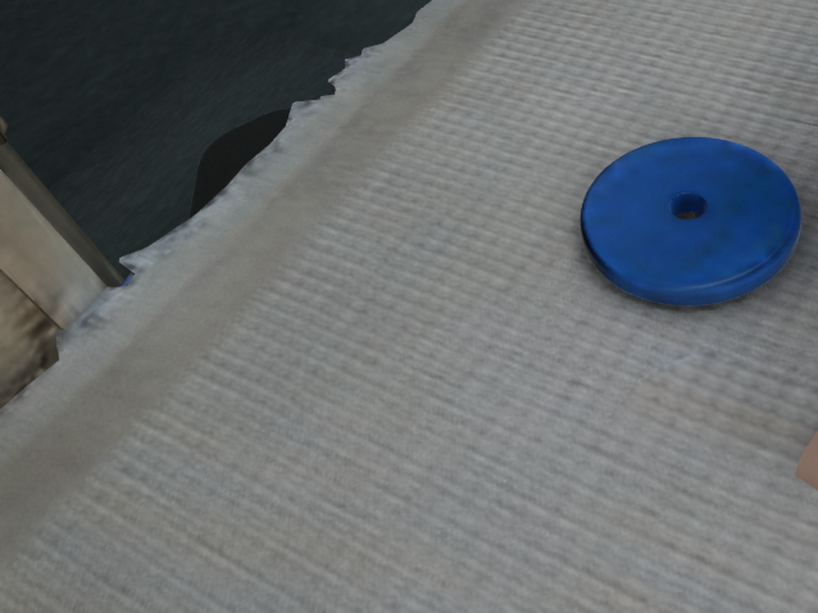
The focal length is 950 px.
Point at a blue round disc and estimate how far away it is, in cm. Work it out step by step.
Pixel: (621, 243)
Endpoints: (579, 221), (801, 221)
Apparent size = 801 - 579 = 222 px
Physical size ≈ 10.4 cm
Depth = focal length · physical size / apparent size = 950 · 10.4 / 222 = 44.5 cm
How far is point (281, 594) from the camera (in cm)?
37.3
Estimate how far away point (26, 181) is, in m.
0.472
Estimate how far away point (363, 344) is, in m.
0.454
